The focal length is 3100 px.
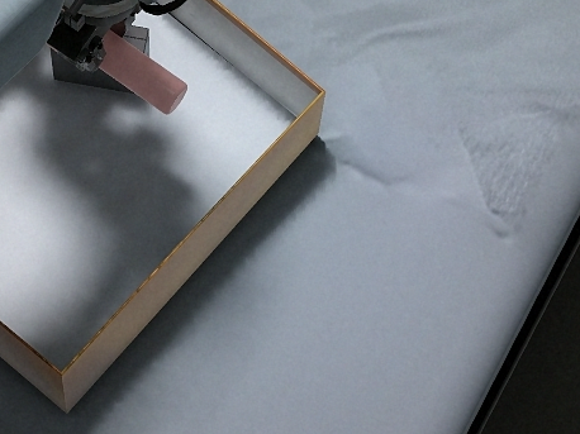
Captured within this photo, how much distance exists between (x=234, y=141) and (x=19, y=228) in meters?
0.177

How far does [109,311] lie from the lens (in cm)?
232.9

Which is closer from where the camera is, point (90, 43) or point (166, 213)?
point (90, 43)

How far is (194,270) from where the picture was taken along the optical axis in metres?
2.339

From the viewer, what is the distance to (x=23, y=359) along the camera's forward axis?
2.257 m

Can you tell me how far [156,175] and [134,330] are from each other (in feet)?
0.420

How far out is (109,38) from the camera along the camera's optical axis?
2.212 m

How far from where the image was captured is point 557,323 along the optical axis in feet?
9.188

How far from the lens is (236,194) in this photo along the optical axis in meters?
2.262

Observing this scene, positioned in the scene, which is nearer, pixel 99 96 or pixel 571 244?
pixel 99 96

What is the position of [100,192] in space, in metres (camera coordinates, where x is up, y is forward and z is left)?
(0.018, 2.354, 0.144)

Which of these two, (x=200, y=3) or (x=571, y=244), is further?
(x=571, y=244)

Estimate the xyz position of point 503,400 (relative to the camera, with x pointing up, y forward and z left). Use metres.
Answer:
(-0.164, 2.779, -0.191)

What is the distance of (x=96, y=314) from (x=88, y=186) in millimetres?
100

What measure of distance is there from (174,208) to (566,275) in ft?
1.885

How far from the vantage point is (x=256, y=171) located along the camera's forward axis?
2264mm

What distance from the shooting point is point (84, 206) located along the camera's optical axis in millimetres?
2350

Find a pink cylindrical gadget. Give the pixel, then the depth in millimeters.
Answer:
(148,87), 2205 millimeters
